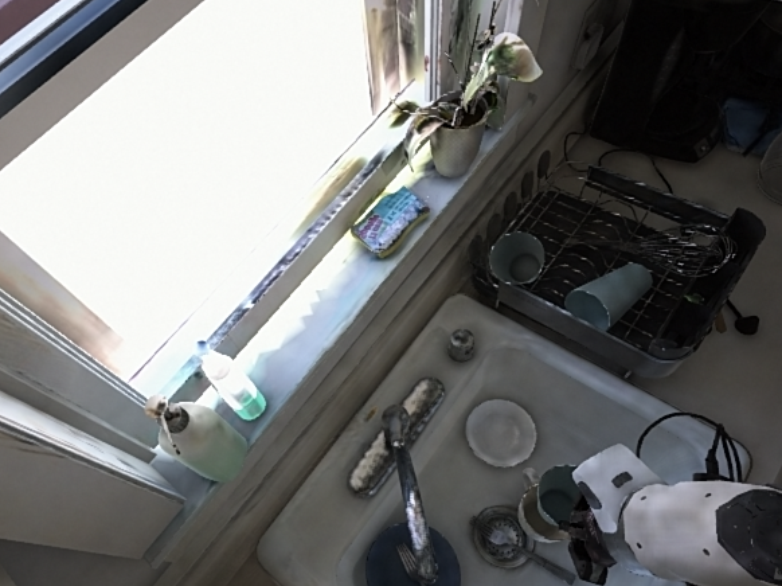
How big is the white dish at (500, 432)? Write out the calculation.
Actual span ≈ 13.7 cm
Opposite edges: (475, 408), (526, 458)
Apparent span = √((526 - 475)² + (458 - 408)²) = 71 px
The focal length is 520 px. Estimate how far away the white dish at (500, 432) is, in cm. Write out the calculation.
Depth = focal length × actual span / apparent span = 520 × 13.7 / 71 = 100.3 cm
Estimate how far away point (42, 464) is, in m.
0.425
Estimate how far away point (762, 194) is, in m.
1.031
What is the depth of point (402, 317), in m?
0.932
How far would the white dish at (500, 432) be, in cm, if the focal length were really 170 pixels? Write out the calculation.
Depth = focal length × actual span / apparent span = 170 × 13.7 / 71 = 32.8 cm
